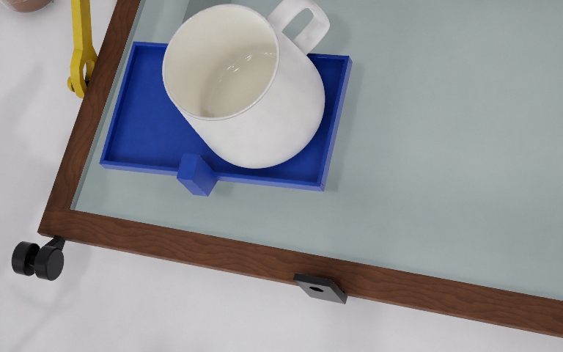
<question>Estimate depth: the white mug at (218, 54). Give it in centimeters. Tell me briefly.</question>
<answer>The camera is 96 centimeters from the white mug at (218, 54).</answer>
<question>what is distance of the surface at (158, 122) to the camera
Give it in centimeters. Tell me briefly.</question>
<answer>99 centimeters or so.</answer>
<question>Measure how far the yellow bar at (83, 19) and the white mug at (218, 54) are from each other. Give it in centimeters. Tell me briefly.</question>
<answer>Around 12 centimeters, point to point.</answer>
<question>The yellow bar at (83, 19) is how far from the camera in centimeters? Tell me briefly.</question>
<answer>I'd say 101 centimeters.</answer>
